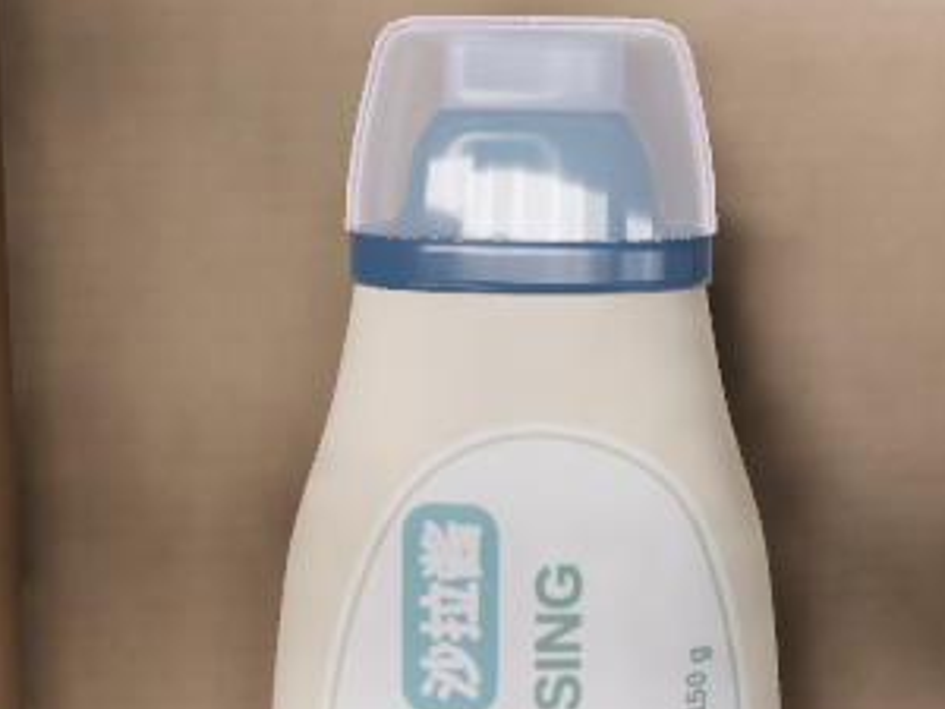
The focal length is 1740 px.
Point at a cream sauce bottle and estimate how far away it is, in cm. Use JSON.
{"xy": [537, 537], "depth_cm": 23.1}
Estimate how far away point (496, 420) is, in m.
0.23
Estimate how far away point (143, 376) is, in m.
0.27
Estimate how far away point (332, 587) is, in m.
0.24
